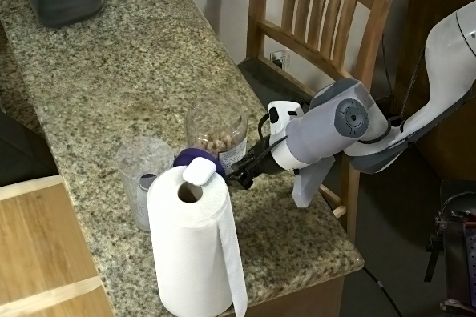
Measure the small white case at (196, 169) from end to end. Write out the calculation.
Physical size ≈ 4.4 cm
Edge pixels: (189, 164), (209, 179)
Apparent size = √((209 - 189)² + (179 - 164)²) = 25 px
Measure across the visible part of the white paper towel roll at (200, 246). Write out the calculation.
Physical size ≈ 15.0 cm
Edge pixels: (153, 254), (237, 240)
Apparent size = √((237 - 153)² + (254 - 240)²) = 85 px
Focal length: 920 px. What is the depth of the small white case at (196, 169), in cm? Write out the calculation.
Distance from the camera = focal length · physical size / apparent size = 920 · 4.4 / 25 = 161.9 cm
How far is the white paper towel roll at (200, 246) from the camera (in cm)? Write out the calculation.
Distance from the camera = focal length · physical size / apparent size = 920 · 15.0 / 85 = 162.4 cm
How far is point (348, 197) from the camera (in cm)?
277.8
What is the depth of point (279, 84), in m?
2.660
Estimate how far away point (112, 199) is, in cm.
192.7
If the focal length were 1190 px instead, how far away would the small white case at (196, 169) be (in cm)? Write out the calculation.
Distance from the camera = focal length · physical size / apparent size = 1190 · 4.4 / 25 = 209.4 cm
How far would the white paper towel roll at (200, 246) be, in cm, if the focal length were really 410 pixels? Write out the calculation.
Distance from the camera = focal length · physical size / apparent size = 410 · 15.0 / 85 = 72.4 cm
